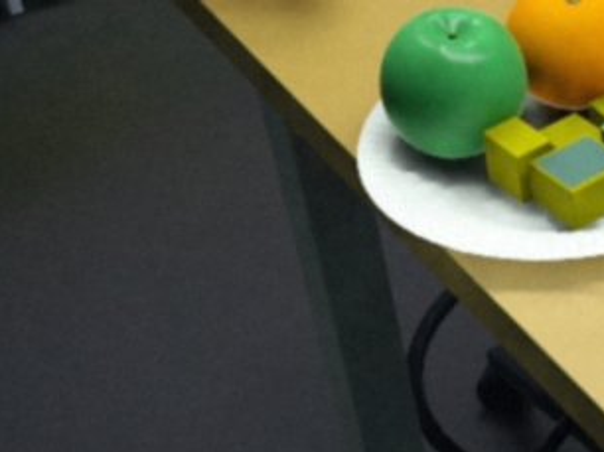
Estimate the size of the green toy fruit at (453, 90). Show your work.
Physical span ≈ 7.8 cm
Edges: (453, 7), (453, 157)
Span in pixels = 157 − 7 = 150 px
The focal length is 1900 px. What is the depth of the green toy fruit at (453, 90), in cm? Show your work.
Depth = focal length × physical span ÷ span in pixels = 1900 × 7.8 ÷ 150 = 98.8 cm
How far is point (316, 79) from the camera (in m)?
1.10
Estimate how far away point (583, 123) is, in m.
1.01
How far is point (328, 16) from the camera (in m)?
1.15
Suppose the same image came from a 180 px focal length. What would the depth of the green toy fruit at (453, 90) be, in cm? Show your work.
Depth = focal length × physical span ÷ span in pixels = 180 × 7.8 ÷ 150 = 9.4 cm
